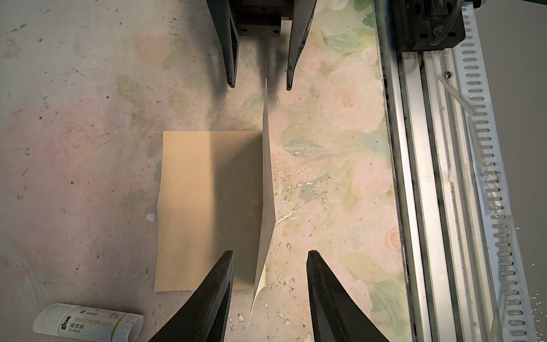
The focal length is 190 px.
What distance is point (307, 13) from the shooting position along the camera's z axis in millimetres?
169

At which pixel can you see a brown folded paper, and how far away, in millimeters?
[200,225], 220 millimeters

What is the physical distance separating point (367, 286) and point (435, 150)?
196 mm

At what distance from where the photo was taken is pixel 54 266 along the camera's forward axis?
0.716ft

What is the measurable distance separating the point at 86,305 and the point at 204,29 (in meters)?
0.37

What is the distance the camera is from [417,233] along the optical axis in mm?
230

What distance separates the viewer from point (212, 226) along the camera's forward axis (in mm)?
219

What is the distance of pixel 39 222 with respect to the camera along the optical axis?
223mm

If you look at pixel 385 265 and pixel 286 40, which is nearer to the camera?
pixel 385 265

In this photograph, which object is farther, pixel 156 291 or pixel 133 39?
pixel 133 39

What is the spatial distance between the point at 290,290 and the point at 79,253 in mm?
253

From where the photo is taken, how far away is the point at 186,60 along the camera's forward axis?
0.809ft

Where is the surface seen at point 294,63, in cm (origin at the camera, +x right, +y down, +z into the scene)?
(2.1, -10.7, 18.6)

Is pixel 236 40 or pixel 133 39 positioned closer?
pixel 236 40

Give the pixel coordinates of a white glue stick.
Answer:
(112, 332)

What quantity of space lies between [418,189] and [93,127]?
16.56 inches

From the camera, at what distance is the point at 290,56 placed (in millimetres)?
184

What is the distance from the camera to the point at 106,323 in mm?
193

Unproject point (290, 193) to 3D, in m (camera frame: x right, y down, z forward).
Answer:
(0.022, 0.028, 0.232)
